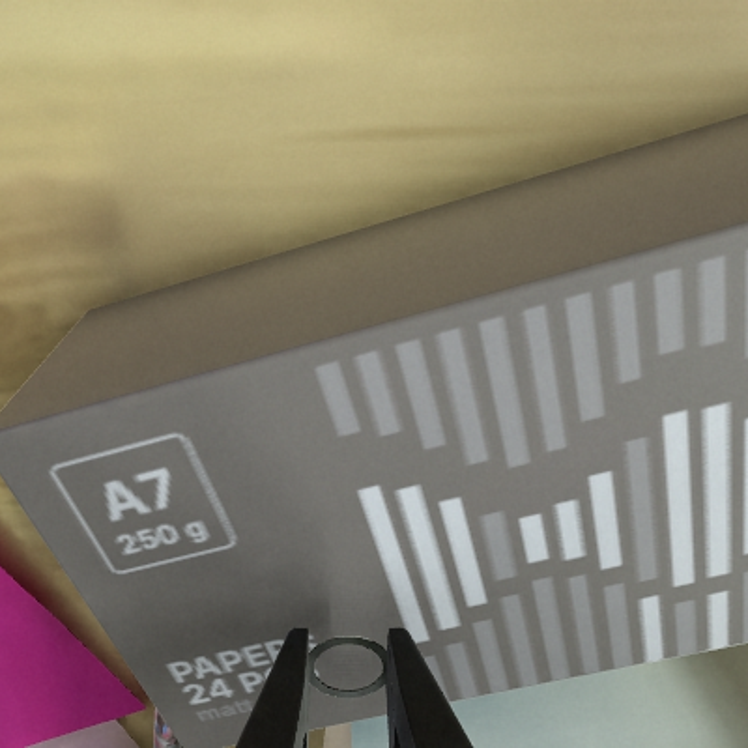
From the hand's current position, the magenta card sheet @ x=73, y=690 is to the left.
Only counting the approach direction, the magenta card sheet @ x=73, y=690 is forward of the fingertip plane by 0.066 m.
